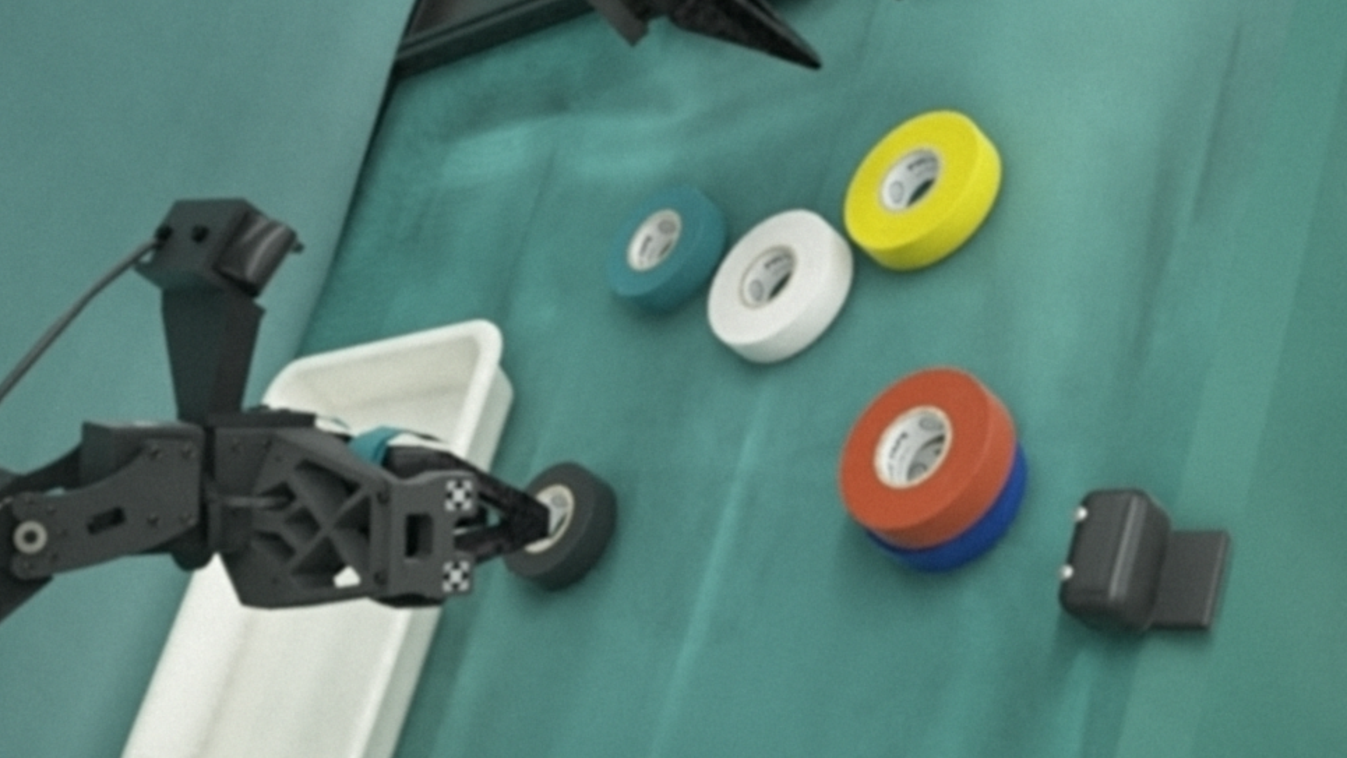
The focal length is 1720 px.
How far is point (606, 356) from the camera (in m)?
0.95
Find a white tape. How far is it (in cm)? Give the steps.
Pixel: (748, 260)
Edges: (728, 344), (831, 230)
Size in pixels = √((831 − 728)² + (344 − 230)²) = 154 px
Actual size ≈ 7.5 cm
Distance = focal length × actual size / size in pixels = 1720 × 7.5 / 154 = 83.8 cm
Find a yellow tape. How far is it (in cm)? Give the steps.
Pixel: (955, 187)
Edges: (865, 249), (981, 133)
Size in pixels = √((981 − 865)² + (249 − 133)²) = 164 px
Actual size ≈ 7.5 cm
Distance = focal length × actual size / size in pixels = 1720 × 7.5 / 164 = 78.7 cm
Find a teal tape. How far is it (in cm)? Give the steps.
Pixel: (676, 275)
Edges: (626, 300), (706, 198)
Size in pixels = √((706 − 626)² + (300 − 198)²) = 130 px
Actual size ≈ 6.9 cm
Distance = focal length × actual size / size in pixels = 1720 × 6.9 / 130 = 91.3 cm
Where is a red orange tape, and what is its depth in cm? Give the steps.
Pixel: (945, 409)
Edges: (862, 523), (992, 393)
Size in pixels = √((992 − 862)² + (523 − 393)²) = 184 px
Actual size ≈ 7.4 cm
Distance = focal length × actual size / size in pixels = 1720 × 7.4 / 184 = 69.2 cm
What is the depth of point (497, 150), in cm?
113.8
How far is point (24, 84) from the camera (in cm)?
109.4
